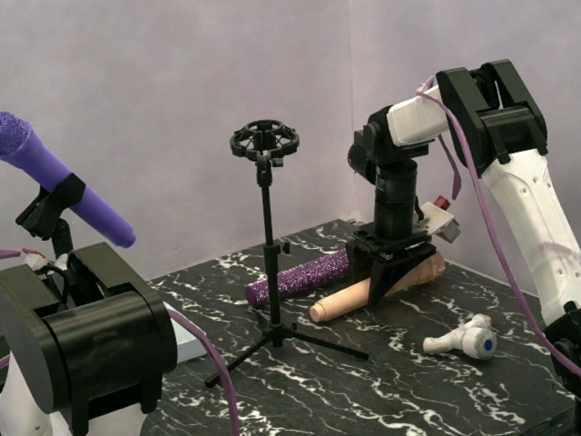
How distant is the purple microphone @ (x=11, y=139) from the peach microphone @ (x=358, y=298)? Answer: 2.0 feet.
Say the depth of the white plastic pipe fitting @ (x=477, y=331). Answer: 4.9 feet.
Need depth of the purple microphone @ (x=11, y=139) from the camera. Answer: 4.0 feet.
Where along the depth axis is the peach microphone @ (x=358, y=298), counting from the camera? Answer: 5.4 feet.
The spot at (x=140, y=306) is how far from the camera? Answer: 2.6 feet.
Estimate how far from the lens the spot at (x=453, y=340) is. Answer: 5.0 feet.
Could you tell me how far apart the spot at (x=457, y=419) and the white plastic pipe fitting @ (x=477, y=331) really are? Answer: 0.5 feet.
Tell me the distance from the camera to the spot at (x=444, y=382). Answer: 4.8 feet.
